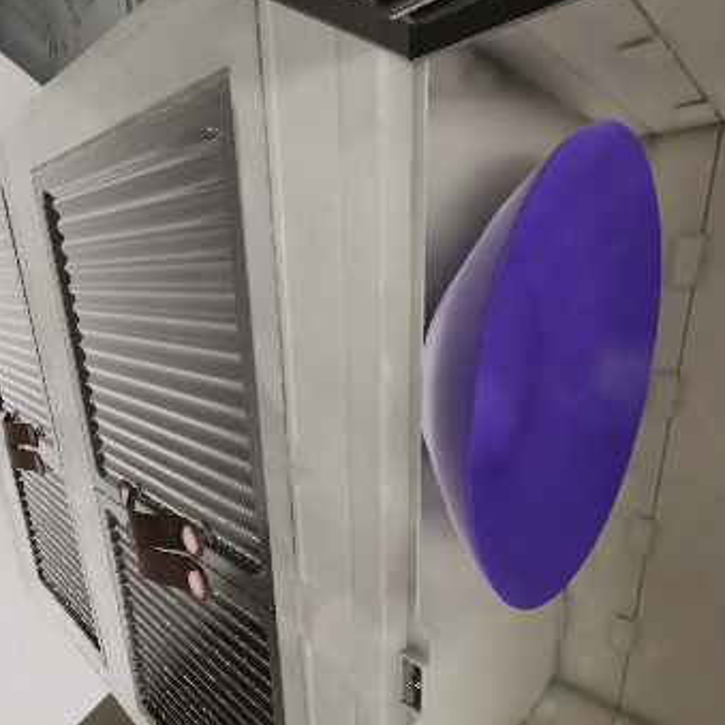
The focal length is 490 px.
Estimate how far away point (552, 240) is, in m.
0.23
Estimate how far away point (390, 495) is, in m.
0.15
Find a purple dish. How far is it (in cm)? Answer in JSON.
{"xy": [580, 360], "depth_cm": 28.3}
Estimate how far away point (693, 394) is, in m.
0.33
